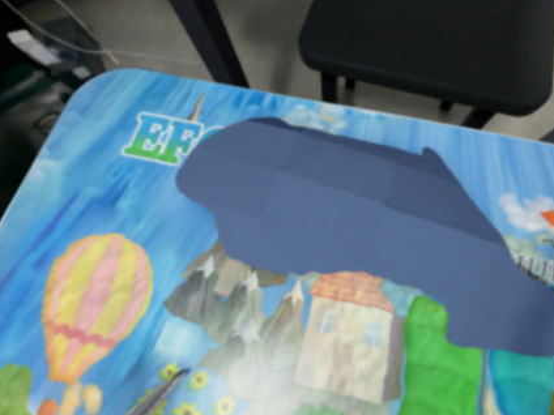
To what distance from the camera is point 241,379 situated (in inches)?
7.89

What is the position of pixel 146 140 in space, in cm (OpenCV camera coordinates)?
(-10.8, -6.0, 27.8)

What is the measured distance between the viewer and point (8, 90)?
1.070 m

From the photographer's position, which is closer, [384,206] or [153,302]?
[384,206]

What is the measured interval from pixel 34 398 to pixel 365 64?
475 millimetres

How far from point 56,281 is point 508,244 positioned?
1.174 ft

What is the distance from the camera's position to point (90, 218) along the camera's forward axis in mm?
264

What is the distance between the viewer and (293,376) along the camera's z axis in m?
0.192

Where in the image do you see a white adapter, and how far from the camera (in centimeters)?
(32, 45), 91.4 centimeters

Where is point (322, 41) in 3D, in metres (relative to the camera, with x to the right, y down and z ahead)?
(0.076, -0.248, 0.404)

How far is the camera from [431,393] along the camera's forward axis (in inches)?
6.60

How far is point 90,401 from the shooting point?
21.9 centimetres

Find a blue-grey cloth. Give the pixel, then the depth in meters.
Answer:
[273, 226], 0.206 meters

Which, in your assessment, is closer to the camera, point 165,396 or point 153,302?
point 165,396

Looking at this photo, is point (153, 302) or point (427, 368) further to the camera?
point (153, 302)

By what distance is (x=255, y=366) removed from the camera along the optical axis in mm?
201

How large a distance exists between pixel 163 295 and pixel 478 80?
457mm

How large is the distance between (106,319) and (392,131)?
0.904ft

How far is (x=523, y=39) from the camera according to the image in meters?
0.337
